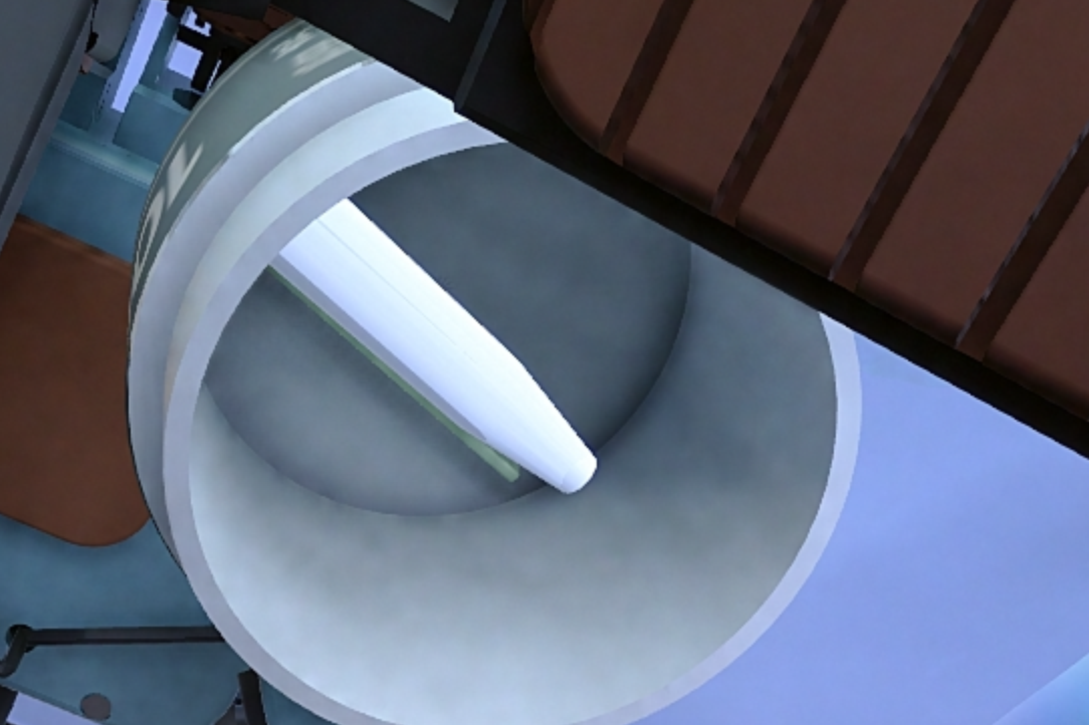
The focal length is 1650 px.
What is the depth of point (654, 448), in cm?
17.2
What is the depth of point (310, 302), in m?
0.165
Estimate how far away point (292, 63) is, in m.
0.141
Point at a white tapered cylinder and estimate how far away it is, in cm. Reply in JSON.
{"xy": [477, 404], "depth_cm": 16.8}
